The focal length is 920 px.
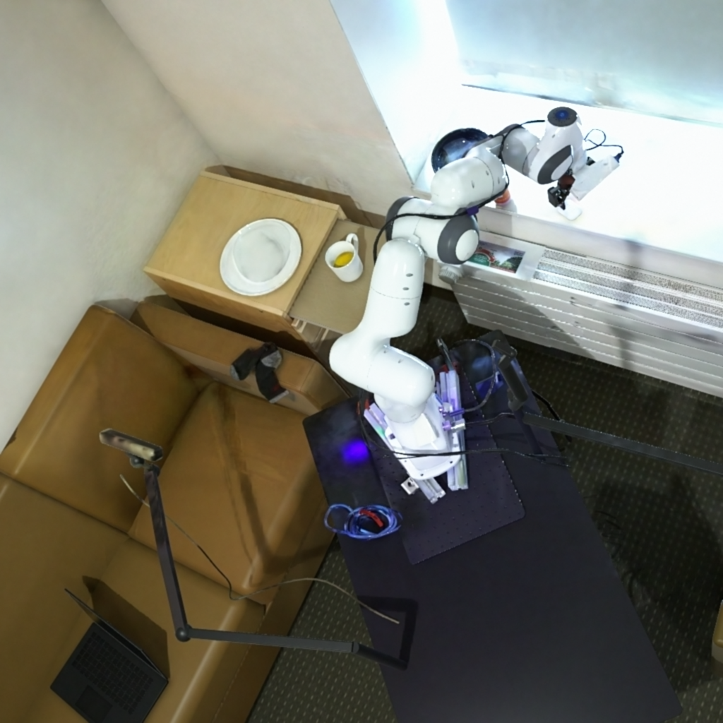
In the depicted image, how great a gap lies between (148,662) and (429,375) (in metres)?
1.24

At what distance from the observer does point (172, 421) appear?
2923 millimetres

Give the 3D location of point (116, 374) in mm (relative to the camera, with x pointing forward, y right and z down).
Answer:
(2756, -737, 39)

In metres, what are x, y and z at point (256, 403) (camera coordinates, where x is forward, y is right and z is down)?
(2.908, -0.332, 0.133)

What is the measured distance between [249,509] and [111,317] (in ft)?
2.31

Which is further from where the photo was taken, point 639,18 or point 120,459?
point 120,459

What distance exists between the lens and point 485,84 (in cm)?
266.0

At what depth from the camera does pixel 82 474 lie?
2.73 meters

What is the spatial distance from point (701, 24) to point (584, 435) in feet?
3.31

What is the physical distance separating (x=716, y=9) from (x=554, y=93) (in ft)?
1.86

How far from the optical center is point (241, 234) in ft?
9.31

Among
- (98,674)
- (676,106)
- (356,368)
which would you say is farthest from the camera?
(98,674)

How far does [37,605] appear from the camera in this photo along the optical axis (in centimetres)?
268.7

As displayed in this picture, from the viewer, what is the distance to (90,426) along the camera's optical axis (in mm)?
2721

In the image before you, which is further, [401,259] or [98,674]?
[98,674]

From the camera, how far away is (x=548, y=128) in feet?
6.92

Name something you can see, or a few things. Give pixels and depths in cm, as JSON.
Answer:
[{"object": "dark grey socks", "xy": [270, 359], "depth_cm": 263.2}, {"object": "black laptop", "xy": [116, 665], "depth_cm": 266.6}, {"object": "white plate", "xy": [256, 246], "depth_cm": 280.2}, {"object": "white cup", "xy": [349, 276], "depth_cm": 265.9}]

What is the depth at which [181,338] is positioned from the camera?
9.214 ft
